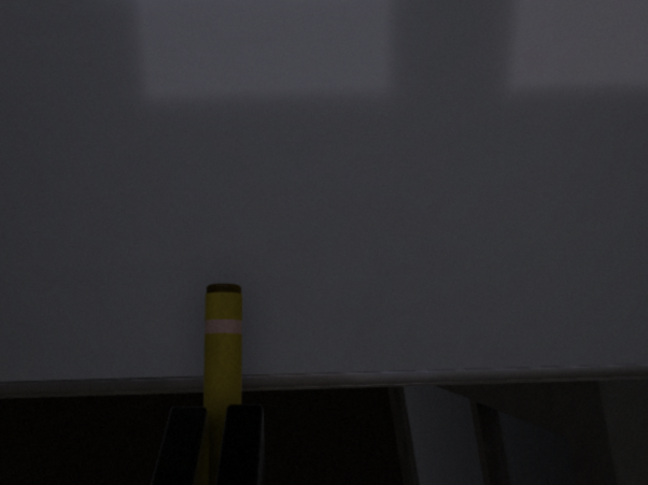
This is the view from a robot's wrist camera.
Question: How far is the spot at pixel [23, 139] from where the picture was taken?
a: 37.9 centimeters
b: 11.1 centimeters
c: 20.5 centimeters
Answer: c

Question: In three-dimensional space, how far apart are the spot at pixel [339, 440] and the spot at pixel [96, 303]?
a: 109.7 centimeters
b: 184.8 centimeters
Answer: a

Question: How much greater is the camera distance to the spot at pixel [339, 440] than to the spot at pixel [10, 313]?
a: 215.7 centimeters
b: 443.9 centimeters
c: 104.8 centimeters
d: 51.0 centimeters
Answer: c

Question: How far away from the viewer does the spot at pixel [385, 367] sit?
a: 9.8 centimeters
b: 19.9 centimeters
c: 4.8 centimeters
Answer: b

